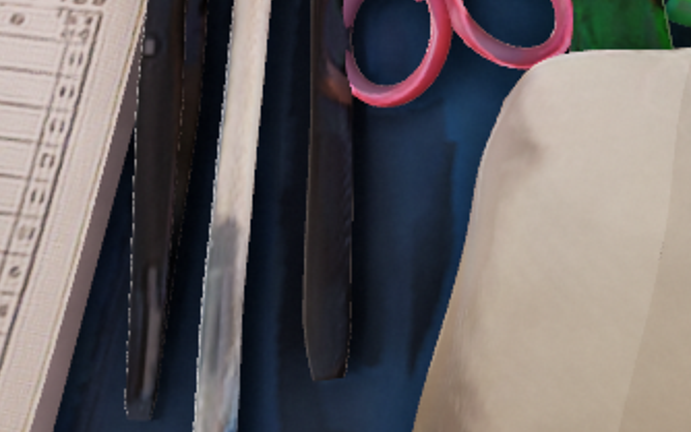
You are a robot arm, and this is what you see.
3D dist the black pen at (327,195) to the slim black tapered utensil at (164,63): 4 cm
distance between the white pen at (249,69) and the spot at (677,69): 9 cm
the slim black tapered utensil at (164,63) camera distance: 15 cm
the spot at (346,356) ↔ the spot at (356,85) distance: 6 cm
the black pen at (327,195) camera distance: 15 cm
